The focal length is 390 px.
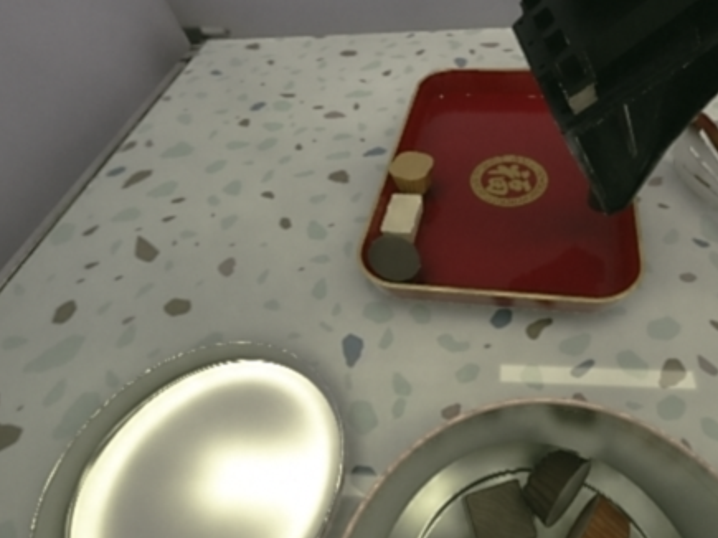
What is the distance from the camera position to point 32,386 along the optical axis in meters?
0.276

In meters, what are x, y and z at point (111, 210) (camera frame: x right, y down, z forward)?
(-0.174, -0.035, 0.376)

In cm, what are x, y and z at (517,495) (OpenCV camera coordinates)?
(6.5, 9.3, 13.5)

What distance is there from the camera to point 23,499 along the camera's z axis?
0.228 meters

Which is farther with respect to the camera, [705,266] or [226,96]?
[226,96]

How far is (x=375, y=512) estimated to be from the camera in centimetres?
13.0

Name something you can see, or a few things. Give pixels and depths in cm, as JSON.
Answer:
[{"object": "dark brown chocolate", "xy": [548, 486], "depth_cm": 12.2}, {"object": "round tin lid", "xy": [246, 479], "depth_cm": 19.8}, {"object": "cream chocolate", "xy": [405, 205], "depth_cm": 27.5}]

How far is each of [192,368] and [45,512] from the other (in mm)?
83

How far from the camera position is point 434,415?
188 millimetres

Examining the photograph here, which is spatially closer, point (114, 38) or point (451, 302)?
point (451, 302)

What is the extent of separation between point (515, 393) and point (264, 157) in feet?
0.944

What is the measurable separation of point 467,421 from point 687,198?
0.238m

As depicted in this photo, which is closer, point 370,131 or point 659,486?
point 659,486

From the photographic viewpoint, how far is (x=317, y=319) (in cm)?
25.1

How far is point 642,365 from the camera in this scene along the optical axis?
6.65 inches

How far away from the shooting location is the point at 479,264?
0.782 ft

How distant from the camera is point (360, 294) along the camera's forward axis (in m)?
0.254

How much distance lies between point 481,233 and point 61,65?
415 mm
